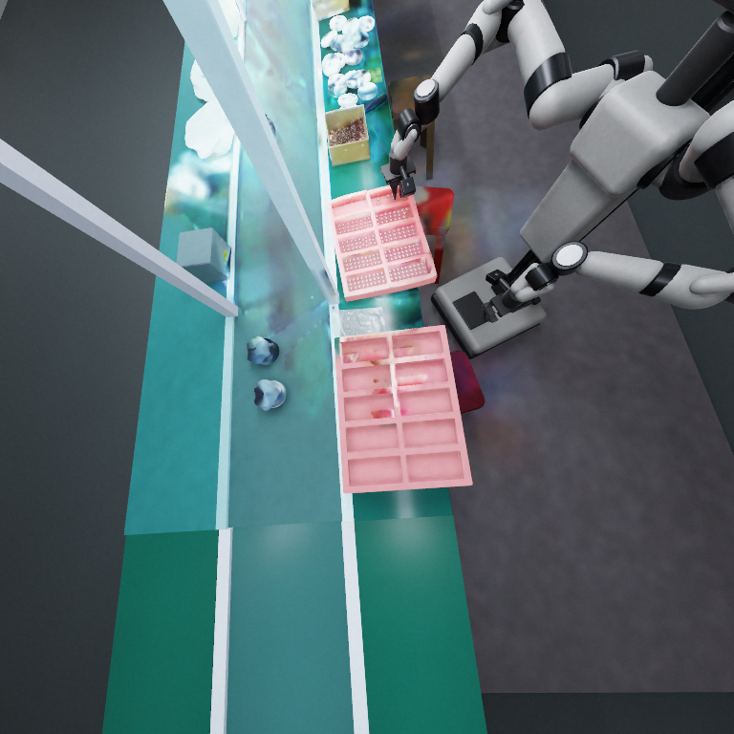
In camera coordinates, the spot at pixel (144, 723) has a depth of 0.582 metres.
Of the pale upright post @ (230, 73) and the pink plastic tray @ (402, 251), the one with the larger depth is the pink plastic tray.
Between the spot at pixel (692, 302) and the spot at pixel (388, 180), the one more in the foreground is the spot at pixel (692, 302).
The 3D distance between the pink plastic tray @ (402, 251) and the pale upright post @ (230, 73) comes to 0.606 metres.
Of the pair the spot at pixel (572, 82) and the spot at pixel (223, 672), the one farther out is the spot at pixel (223, 672).
